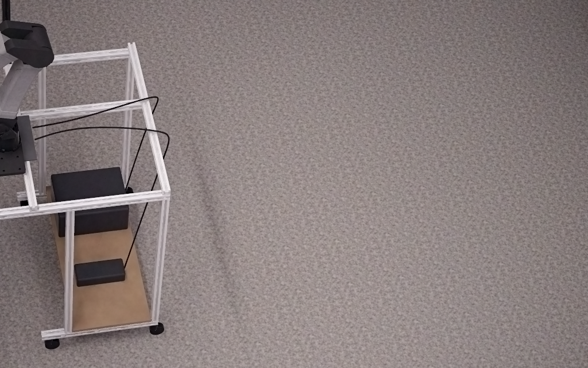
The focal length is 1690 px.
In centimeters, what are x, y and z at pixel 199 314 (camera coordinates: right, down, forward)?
(-27.5, 37.8, 490.7)

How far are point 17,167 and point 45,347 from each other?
71.0cm

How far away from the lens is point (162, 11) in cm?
563.0

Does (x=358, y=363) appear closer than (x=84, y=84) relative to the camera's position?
Yes

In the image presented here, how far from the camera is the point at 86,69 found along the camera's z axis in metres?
5.435

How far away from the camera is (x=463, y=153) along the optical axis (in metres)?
5.400

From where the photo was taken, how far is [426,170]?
210.22 inches

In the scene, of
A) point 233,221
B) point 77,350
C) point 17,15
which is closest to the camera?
point 77,350

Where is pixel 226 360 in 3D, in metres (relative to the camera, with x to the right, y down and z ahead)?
(-0.193, 0.503, 4.822)

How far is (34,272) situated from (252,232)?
668mm

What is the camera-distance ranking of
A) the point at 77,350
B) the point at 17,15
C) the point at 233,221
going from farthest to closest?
1. the point at 17,15
2. the point at 233,221
3. the point at 77,350

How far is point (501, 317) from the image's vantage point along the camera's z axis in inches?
197.83

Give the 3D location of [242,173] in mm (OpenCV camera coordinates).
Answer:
(-160, -31, 5245)

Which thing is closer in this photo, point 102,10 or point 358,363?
point 358,363

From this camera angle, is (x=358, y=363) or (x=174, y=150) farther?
(x=174, y=150)

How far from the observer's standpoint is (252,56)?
18.217 ft

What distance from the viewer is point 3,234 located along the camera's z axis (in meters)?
5.001

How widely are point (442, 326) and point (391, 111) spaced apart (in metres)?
0.831

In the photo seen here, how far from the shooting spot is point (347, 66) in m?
5.573

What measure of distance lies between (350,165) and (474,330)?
2.266ft

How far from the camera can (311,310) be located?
16.274 ft

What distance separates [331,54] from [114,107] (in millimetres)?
1327

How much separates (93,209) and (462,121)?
131.6 centimetres
